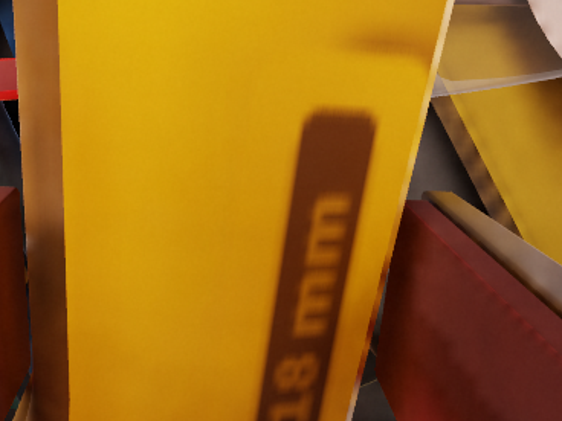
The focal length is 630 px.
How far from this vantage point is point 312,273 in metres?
0.06

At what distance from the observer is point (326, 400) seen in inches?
2.70

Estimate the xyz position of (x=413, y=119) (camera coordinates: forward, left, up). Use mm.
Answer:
(60, -12, 8)

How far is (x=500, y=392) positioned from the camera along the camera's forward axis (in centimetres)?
4.9

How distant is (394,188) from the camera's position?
6.2cm

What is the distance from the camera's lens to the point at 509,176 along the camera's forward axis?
0.13 metres

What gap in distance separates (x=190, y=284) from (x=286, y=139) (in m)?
0.02

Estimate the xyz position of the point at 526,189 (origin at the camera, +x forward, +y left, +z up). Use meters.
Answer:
(0.131, -0.048, 0.004)

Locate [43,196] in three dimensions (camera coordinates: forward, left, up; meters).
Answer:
(0.051, 0.020, 0.001)

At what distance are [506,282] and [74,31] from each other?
39 millimetres

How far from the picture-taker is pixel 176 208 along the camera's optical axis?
2.13 inches

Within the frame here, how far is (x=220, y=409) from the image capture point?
6.4 centimetres

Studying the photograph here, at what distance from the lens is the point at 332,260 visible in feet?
0.20

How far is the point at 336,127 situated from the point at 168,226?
17 mm

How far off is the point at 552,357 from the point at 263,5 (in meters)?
0.03

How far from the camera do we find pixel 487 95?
12.9 centimetres
